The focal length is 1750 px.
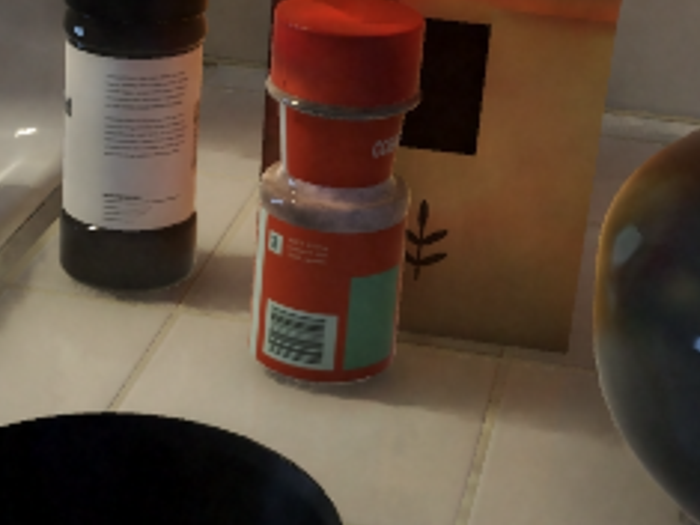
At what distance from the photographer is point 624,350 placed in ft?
1.474

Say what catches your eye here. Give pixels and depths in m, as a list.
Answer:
- red capped spice jar (305,198): 0.503 m

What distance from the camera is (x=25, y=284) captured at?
1.876ft

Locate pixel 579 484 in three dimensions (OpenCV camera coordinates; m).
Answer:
(0.063, 0.061, 0.485)

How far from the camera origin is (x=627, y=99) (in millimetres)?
779

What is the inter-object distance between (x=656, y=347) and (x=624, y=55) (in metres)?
0.361

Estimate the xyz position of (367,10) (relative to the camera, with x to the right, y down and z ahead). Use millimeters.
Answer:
(5, -72, 500)

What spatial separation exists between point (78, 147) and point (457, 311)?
13.1cm

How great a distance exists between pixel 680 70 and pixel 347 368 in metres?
0.312

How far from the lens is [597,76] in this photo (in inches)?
20.45

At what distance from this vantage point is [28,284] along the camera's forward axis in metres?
0.572

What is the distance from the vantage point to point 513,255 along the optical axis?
0.546 meters

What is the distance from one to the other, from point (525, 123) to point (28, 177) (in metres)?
0.222

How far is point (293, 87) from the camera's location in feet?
1.604

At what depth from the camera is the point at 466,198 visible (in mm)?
540
